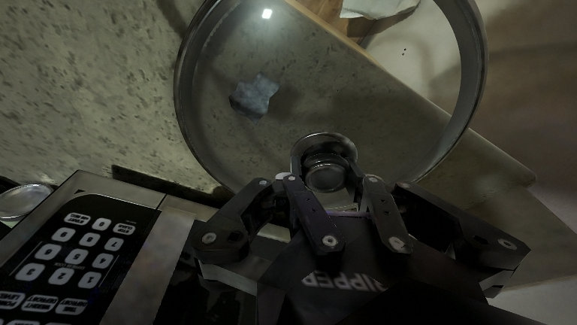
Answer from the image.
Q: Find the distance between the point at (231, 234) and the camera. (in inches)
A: 3 inches
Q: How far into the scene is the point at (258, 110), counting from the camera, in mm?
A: 143 millimetres
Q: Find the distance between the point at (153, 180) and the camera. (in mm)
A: 259 millimetres
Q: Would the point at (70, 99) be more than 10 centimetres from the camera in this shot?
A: yes
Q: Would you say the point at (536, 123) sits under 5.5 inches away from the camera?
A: no
